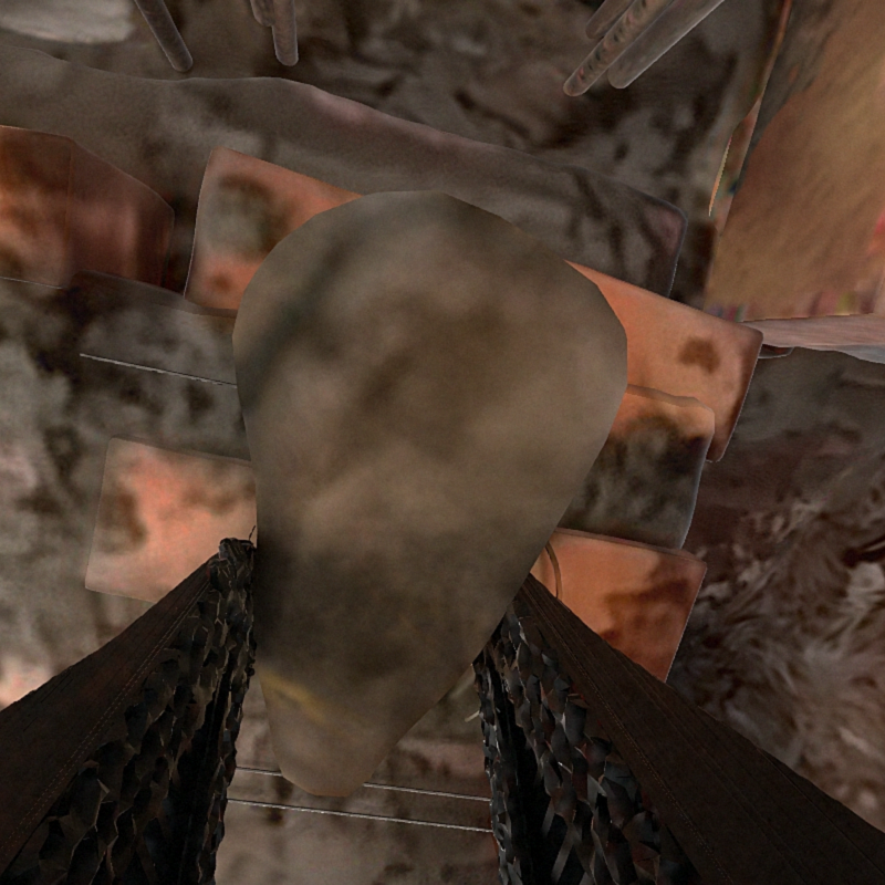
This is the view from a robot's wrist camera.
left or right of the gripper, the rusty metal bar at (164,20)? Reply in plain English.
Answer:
That's left.
